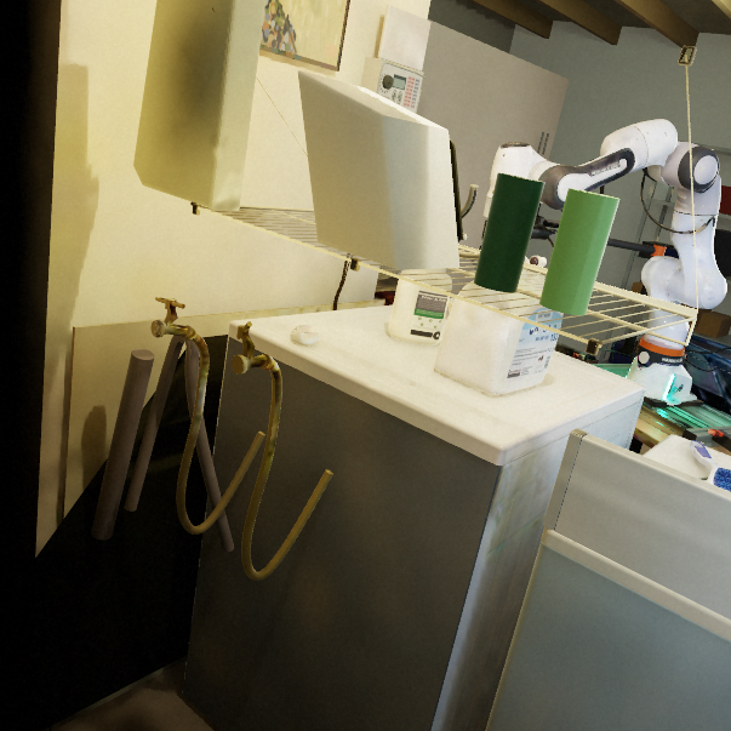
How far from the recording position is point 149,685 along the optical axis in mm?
1898

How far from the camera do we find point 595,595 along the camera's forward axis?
1.09m

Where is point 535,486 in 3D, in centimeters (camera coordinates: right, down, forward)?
(31.4, 22.4, 133.1)

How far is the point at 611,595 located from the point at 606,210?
23.29 inches

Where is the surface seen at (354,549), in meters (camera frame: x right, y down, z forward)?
(-0.020, 0.358, 1.408)

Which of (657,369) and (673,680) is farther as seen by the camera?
(657,369)

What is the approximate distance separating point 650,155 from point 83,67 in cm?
126.9

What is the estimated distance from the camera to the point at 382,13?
175.2cm

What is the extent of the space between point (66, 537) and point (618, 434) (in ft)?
4.04

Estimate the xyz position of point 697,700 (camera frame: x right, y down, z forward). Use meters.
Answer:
(0.475, 0.478, 1.018)

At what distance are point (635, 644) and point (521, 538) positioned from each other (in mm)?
334

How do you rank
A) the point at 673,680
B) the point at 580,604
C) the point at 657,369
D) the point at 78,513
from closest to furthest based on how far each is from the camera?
the point at 673,680 → the point at 580,604 → the point at 78,513 → the point at 657,369

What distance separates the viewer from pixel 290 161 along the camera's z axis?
168.9 cm

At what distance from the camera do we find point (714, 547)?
97.5 cm

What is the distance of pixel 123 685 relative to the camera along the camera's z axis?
1846 millimetres

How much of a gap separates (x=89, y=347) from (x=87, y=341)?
0.01 metres

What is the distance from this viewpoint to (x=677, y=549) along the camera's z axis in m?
1.01

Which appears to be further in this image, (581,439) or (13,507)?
(13,507)

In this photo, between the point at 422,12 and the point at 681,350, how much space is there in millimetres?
1143

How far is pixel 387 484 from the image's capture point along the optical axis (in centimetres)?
133.4

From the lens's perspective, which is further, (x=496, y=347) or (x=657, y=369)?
(x=657, y=369)

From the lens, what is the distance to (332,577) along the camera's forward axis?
1457mm

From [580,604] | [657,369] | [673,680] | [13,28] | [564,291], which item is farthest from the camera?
[657,369]
